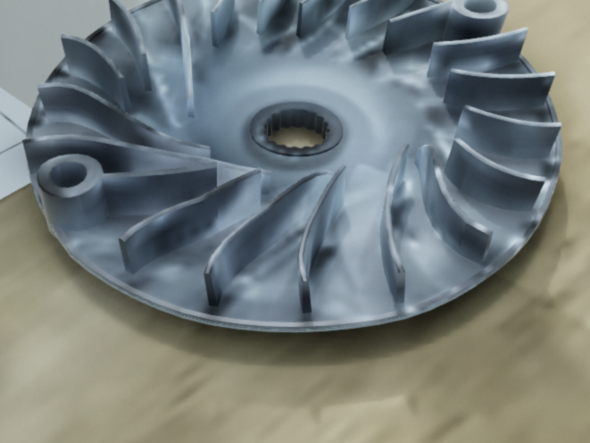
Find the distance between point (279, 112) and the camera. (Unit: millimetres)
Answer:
229 mm
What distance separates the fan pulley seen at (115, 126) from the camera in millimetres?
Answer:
213 mm
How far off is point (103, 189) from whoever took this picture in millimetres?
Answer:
194 mm
